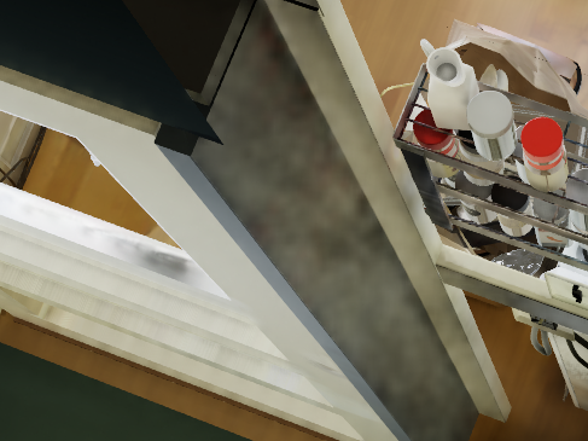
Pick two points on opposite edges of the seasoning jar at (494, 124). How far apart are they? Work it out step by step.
Physical size ~ 4.2 cm
Endpoints: (472, 132), (513, 118)
Size in pixels = sqrt((513 - 472)**2 + (132 - 118)**2) = 43 px
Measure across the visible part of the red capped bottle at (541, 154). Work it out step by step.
Physical size ~ 4.1 cm
Endpoints: (523, 157), (566, 151)
Size in pixels = sqrt((566 - 523)**2 + (157 - 151)**2) = 43 px
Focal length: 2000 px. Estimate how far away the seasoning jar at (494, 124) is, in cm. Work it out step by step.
Depth = focal length * physical size / size in pixels = 2000 * 4.2 / 43 = 195.3 cm
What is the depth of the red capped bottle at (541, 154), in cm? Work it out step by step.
Depth = focal length * physical size / size in pixels = 2000 * 4.1 / 43 = 190.7 cm
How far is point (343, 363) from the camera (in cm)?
248.2
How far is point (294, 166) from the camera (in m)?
1.90
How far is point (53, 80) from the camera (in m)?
1.62
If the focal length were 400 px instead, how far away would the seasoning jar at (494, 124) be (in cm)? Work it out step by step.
Depth = focal length * physical size / size in pixels = 400 * 4.2 / 43 = 39.1 cm
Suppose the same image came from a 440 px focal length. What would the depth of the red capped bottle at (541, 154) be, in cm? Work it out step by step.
Depth = focal length * physical size / size in pixels = 440 * 4.1 / 43 = 42.0 cm
